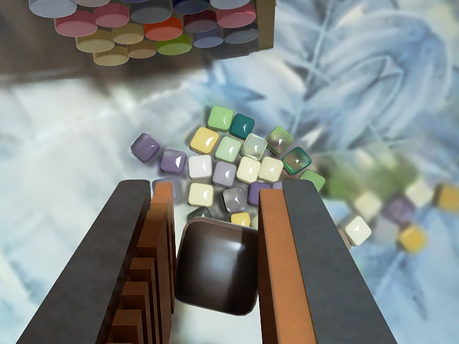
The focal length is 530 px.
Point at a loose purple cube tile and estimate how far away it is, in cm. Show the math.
Location: (174, 162)
Edges: (162, 158), (185, 164)
Apparent span = sqrt((185 - 162)^2 + (164 - 158)^2) = 24 px
True span: about 1.2 cm
Distance from the camera = focal length * true span / apparent span = 530 * 1.2 / 24 = 26.5 cm
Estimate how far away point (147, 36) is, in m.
0.221
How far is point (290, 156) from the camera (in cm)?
25.1
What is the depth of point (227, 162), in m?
0.253
